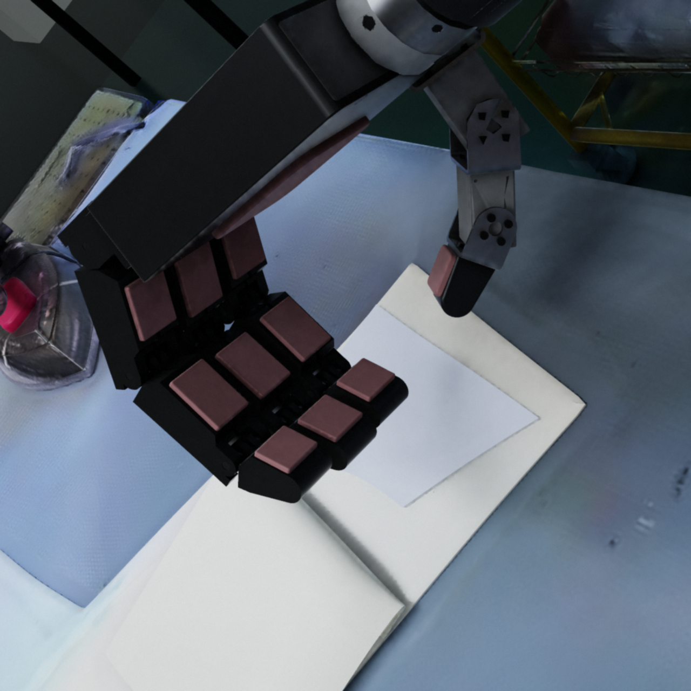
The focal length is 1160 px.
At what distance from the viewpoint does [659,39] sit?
4.624 feet

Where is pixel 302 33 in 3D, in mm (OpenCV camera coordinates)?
(-14, -102, 382)

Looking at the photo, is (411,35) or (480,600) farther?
(480,600)

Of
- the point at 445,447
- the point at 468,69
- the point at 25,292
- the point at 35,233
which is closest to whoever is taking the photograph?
the point at 468,69

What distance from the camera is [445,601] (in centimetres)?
51.8

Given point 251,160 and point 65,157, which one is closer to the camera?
point 251,160

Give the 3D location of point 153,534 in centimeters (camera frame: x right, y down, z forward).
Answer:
(-11.7, 11.5, 70.7)

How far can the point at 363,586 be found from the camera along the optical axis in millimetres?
531

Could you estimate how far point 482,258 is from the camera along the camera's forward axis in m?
0.512

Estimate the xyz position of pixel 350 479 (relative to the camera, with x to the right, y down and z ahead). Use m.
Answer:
(0.003, 0.070, 0.603)

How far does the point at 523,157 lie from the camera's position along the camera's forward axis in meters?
2.048

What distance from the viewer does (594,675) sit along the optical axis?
0.446 m

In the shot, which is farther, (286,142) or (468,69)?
(468,69)

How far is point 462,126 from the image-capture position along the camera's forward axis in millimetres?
493

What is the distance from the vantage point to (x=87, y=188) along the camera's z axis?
110.9 centimetres

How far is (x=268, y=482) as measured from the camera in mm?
493

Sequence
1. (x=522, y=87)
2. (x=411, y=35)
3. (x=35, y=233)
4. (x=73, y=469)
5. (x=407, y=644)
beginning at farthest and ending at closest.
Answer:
(x=522, y=87)
(x=35, y=233)
(x=73, y=469)
(x=407, y=644)
(x=411, y=35)

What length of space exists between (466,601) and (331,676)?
71 mm

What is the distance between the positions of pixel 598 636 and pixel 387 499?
149 millimetres

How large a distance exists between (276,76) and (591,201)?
0.862 feet

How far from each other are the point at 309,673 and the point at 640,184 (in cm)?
142.0

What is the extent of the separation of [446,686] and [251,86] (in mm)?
263

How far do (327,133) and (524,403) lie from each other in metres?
0.187
